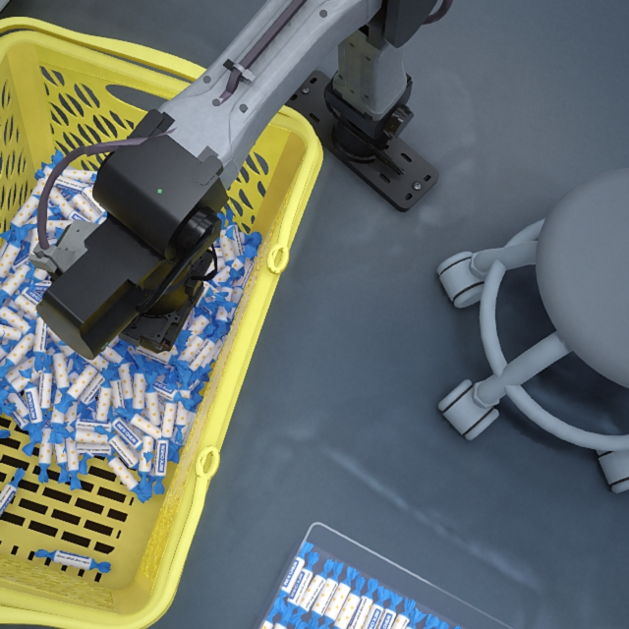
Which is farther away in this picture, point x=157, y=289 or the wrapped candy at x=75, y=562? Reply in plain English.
In terms of distance to the camera, between point x=157, y=289 and the wrapped candy at x=75, y=562 the larger belongs to the wrapped candy at x=75, y=562.
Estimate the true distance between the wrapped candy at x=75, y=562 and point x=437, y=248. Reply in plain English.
The 3D distance between the wrapped candy at x=75, y=562 and point x=437, y=248 comes to 51.8 cm.
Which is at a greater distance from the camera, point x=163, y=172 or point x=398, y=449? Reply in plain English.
Between point x=163, y=172 and point x=398, y=449, the object deeper in the scene is point x=398, y=449.
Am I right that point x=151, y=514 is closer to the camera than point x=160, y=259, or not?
nope
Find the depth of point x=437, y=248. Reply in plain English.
The z-distance from the camera to point x=437, y=248 is 107.7 cm.
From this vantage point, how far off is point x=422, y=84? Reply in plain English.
The camera depth at point x=422, y=84 is 115.5 cm.
